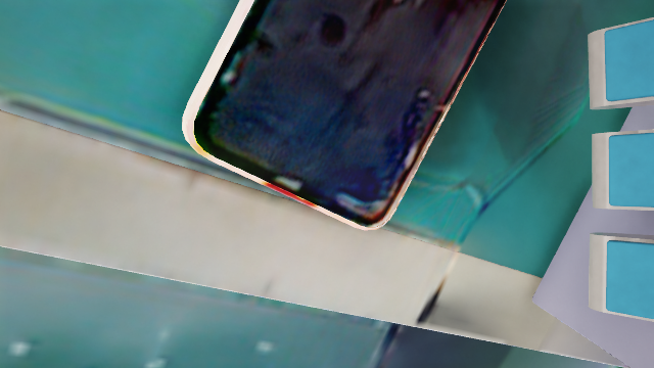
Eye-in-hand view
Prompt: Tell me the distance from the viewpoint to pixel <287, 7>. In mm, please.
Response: It's roughly 132 mm from the lens.

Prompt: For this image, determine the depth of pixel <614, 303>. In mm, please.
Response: I'd say 149 mm.

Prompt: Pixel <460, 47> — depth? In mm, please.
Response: The camera is 160 mm from pixel <460, 47>.

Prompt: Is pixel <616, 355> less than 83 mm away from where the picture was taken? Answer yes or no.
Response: No.

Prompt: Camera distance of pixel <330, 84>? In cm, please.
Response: Depth: 14.3 cm.

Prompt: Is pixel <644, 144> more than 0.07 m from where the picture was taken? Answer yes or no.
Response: Yes.

